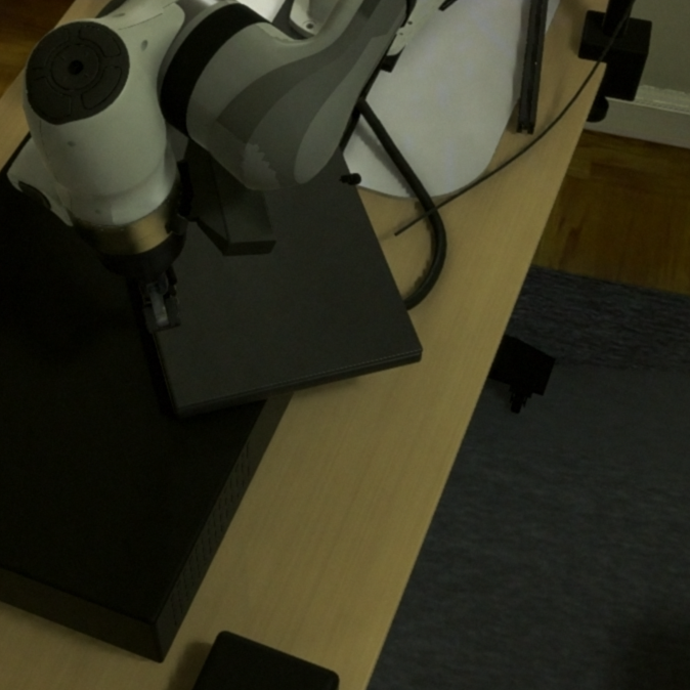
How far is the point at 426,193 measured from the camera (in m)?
1.421

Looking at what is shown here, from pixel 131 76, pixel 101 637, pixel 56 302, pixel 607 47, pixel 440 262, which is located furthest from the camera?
pixel 607 47

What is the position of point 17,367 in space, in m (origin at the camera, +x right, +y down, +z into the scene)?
(-0.295, 0.020, 1.193)

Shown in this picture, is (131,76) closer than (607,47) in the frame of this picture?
Yes

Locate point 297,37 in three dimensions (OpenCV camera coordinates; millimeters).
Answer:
(-56, -361, 1549)

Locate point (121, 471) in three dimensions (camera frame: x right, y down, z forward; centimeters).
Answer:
(-19.2, 10.9, 113.5)

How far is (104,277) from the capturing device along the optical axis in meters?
1.254

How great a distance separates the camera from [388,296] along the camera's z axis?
1.225 metres

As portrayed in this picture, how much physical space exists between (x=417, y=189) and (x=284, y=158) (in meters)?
0.568

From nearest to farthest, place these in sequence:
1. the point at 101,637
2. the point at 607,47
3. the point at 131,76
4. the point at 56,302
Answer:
the point at 131,76, the point at 101,637, the point at 56,302, the point at 607,47

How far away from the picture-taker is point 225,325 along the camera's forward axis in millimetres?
1199

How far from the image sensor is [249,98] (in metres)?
0.858

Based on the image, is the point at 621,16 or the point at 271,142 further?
the point at 621,16

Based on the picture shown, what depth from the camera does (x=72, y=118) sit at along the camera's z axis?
0.829 metres

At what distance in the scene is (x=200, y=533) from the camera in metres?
1.107

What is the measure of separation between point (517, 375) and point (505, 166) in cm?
82.0

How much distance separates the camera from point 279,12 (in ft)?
5.156

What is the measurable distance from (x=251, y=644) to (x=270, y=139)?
44.8 centimetres

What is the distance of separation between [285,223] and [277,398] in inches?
6.78

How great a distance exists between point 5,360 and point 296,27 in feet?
1.908

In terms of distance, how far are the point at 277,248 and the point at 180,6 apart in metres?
0.394

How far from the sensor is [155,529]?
1104mm

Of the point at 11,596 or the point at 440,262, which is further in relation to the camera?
the point at 440,262
